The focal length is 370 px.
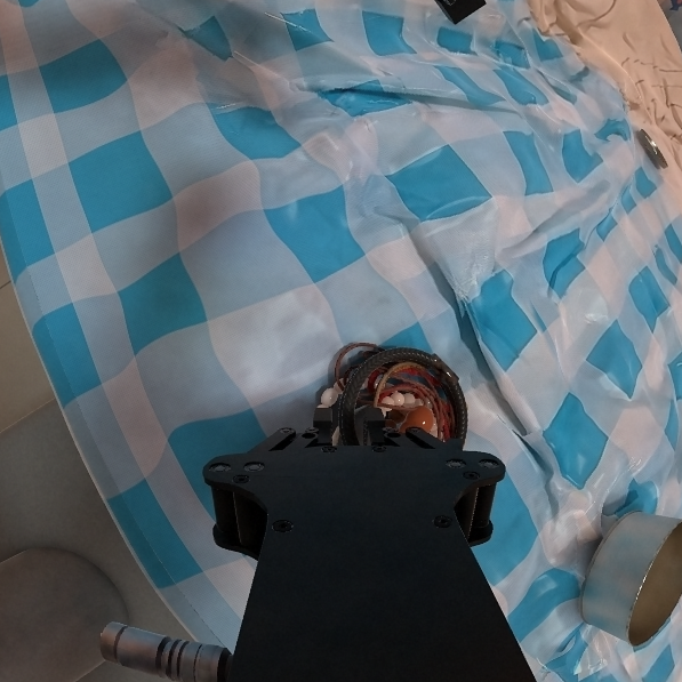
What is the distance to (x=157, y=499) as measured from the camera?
15.5cm

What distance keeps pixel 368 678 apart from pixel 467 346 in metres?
0.21

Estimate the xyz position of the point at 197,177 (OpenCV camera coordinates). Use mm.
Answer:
(-87, -99, 195)

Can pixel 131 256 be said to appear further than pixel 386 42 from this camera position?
No

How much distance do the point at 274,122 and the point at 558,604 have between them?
0.41 meters

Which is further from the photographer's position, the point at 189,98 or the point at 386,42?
the point at 386,42

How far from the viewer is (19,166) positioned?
139 millimetres

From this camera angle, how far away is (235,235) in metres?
0.20

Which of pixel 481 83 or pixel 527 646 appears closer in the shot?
pixel 527 646

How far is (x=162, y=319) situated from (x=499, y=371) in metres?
0.20

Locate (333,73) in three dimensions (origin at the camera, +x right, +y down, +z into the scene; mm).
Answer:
(-5, -205, 228)

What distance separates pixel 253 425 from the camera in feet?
0.59

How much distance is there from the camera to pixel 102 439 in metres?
0.15

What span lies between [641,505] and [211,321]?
35.4cm

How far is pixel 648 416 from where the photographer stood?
0.24 meters

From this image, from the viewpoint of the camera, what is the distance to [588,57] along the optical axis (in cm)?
36.6

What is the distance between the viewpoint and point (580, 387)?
9.87 inches
